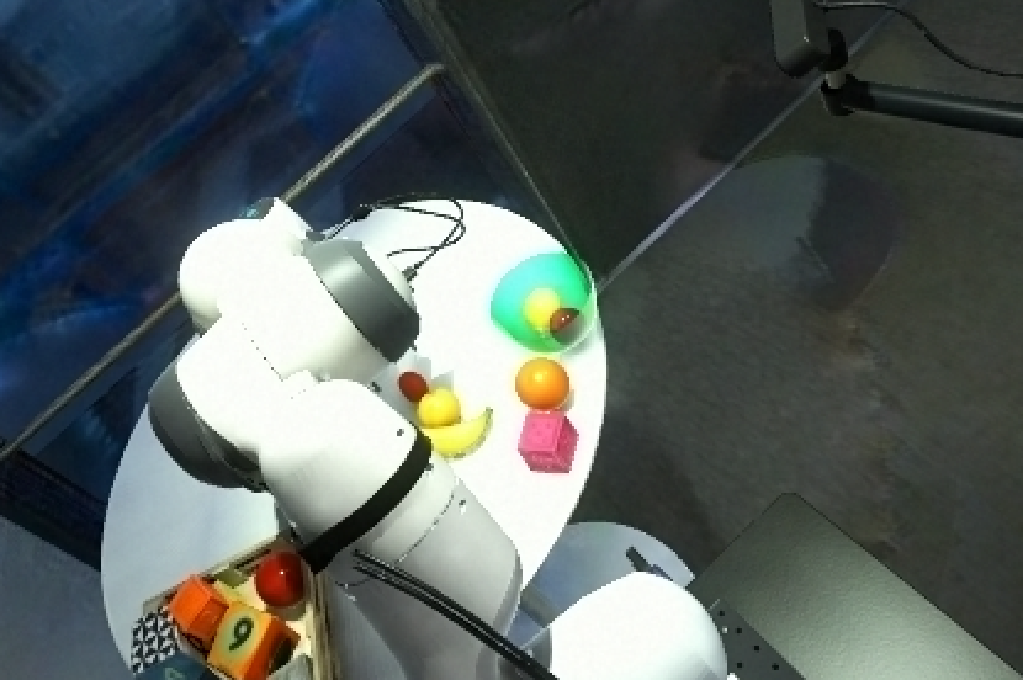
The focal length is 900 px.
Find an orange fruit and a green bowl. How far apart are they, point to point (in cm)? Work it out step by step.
Orange fruit: pixel (531, 390), depth ≈ 116.9 cm
Green bowl: pixel (558, 274), depth ≈ 129.9 cm
Gap in the image plane ≈ 15.9 cm
Depth gap = 129.9 − 116.9 = 13.0 cm
Distance = √(gap in the image plane² + depth gap²) = √(15.9² + 13.0²) = 20.5 cm
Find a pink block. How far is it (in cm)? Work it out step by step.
Location: (541, 429)
Edges: (540, 472), (555, 411)
Span in the image = √((555 − 540)² + (472 − 411)²) = 63 px
Real span ≈ 8.3 cm
Depth = focal length × real span ÷ span in the image = 900 × 8.3 ÷ 63 = 118.6 cm
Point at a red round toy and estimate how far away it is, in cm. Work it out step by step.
Location: (274, 575)
Edges: (279, 552), (279, 607)
Span in the image = 607 − 552 = 55 px
Real span ≈ 6.9 cm
Depth = focal length × real span ÷ span in the image = 900 × 6.9 ÷ 55 = 112.9 cm
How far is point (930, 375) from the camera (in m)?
2.06
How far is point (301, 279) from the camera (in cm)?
65.0
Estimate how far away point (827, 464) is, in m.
2.05
